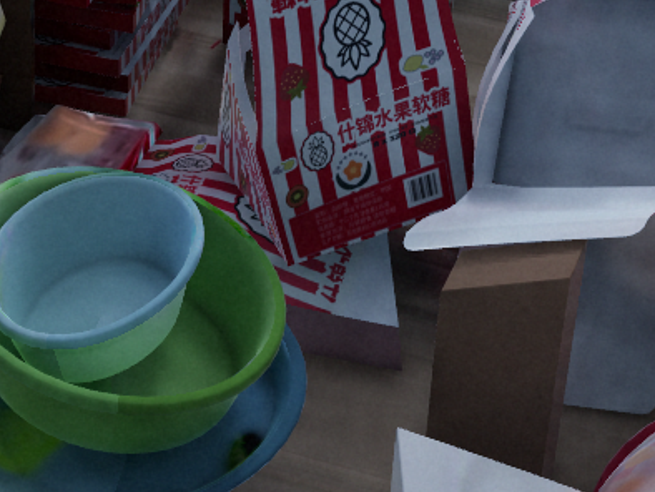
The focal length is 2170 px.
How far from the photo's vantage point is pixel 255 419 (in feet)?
5.952

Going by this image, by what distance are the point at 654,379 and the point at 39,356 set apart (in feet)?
2.129

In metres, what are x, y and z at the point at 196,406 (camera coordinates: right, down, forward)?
(-0.100, 0.123, 1.658)

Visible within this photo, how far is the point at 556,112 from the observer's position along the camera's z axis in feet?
7.067

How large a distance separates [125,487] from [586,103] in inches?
26.60

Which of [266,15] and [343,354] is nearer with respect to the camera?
[266,15]

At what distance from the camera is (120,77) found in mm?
2371

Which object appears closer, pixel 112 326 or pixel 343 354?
pixel 112 326

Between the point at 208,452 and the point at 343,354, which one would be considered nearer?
the point at 208,452

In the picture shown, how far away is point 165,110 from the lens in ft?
7.895

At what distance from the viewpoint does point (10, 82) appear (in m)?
2.320

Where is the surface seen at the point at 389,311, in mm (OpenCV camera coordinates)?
(59, 63, 2069)

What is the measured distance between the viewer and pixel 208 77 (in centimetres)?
246.3

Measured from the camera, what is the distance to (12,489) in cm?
168.7

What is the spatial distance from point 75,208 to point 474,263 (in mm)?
336

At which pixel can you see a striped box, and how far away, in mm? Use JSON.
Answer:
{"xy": [389, 82], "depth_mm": 2038}

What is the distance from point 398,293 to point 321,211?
16.1 centimetres

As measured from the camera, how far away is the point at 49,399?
165.3cm
